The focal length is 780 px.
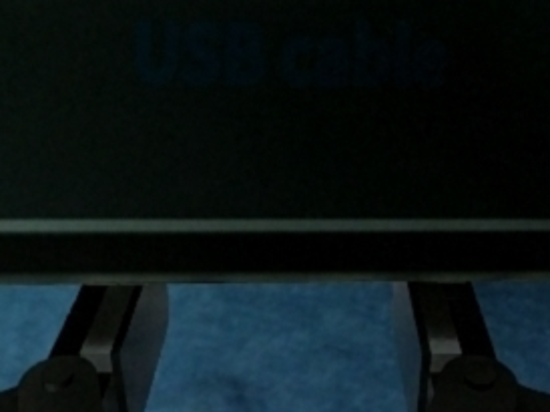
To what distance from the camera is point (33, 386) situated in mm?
123

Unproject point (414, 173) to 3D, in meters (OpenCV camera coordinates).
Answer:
(0.021, -0.005, 0.113)

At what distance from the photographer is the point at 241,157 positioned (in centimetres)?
11.2

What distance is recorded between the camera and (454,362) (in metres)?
0.124

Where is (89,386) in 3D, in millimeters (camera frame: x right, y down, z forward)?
(-28, 28, 122)

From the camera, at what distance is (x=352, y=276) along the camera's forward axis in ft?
0.370

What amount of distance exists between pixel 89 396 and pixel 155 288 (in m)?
0.039

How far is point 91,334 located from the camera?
13.5 cm

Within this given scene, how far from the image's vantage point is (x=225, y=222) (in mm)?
112

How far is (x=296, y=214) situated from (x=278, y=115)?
0.047 feet

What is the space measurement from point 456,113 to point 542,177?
0.052ft

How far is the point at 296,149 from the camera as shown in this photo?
11.2 cm

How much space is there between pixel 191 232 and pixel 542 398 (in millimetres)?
62

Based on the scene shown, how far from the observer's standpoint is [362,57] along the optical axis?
0.112 m

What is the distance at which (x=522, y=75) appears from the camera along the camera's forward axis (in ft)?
0.367

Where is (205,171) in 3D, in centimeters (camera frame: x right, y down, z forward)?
(-1.0, -0.5, 11.2)
